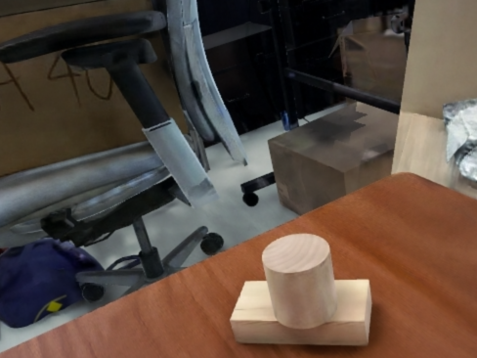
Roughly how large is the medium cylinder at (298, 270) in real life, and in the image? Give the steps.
Real size ≈ 4.1 cm
Endpoints: (292, 234), (310, 328)
Size in the image = √((310 − 292)² + (328 − 234)²) = 96 px
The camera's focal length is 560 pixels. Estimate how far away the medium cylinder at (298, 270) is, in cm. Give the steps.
Distance = focal length × real size / size in the image = 560 × 4.1 / 96 = 23.9 cm
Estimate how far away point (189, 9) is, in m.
0.966
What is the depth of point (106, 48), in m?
0.884
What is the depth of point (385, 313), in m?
0.255
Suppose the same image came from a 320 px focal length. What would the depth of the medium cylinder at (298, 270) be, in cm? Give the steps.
Distance = focal length × real size / size in the image = 320 × 4.1 / 96 = 13.7 cm
